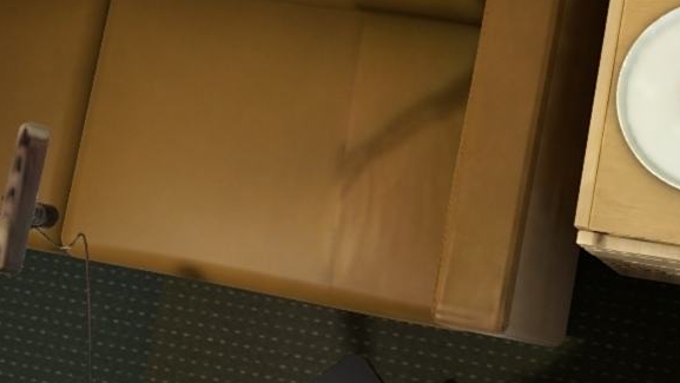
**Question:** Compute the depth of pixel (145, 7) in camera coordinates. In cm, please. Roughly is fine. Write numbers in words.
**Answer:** two hundred thirty-nine centimetres

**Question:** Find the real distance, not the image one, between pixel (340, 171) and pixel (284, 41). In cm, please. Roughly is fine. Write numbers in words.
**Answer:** twenty-five centimetres

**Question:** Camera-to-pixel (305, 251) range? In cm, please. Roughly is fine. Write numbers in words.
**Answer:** two hundred twenty-five centimetres

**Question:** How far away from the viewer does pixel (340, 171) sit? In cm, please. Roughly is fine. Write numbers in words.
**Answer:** two hundred twenty-four centimetres

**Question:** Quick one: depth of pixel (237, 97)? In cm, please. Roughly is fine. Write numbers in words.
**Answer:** two hundred thirty-one centimetres

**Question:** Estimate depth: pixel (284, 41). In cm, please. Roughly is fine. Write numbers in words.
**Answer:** two hundred thirty centimetres

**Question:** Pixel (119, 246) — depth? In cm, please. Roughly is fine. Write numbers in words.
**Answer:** two hundred thirty-five centimetres

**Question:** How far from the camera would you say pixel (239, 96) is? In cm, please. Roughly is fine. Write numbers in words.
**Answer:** two hundred thirty-one centimetres

